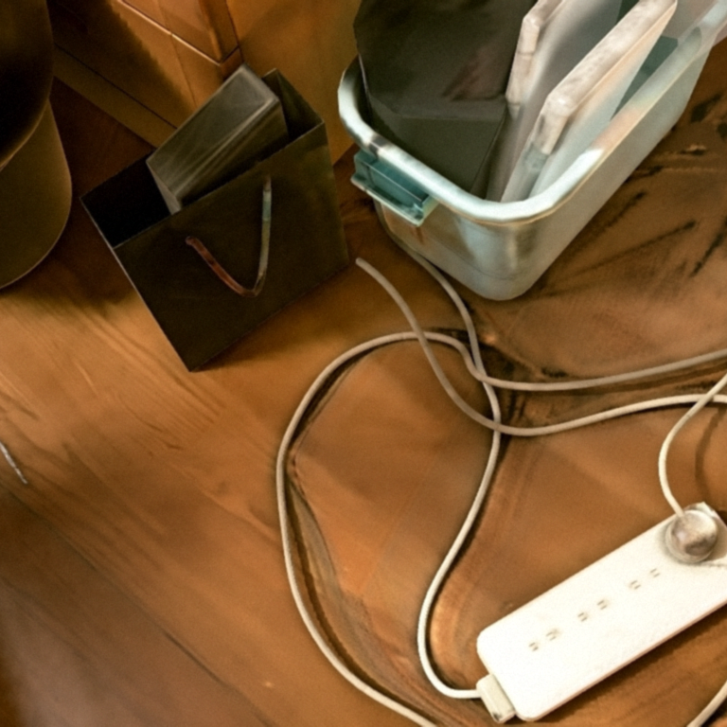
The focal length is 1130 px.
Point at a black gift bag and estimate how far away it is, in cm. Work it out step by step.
Location: (284, 203)
Edges: (133, 285), (330, 155)
Size in pixels = √((330 − 133)² + (285 − 155)²) = 236 px
Real size ≈ 16.7 cm
Distance from the camera = focal length × real size ÷ size in pixels = 1130 × 16.7 ÷ 236 = 80.0 cm
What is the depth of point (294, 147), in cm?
76.8
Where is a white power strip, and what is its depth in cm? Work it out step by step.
Location: (633, 593)
Edges: (581, 570), (635, 659)
Size in pixels = √((635 − 581)² + (659 − 570)²) = 104 px
Real size ≈ 6.9 cm
Distance from the camera = focal length × real size ÷ size in pixels = 1130 × 6.9 ÷ 104 = 75.0 cm
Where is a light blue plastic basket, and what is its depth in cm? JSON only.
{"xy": [431, 203], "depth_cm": 79.9}
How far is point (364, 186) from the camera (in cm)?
82.2
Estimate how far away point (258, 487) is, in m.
0.897
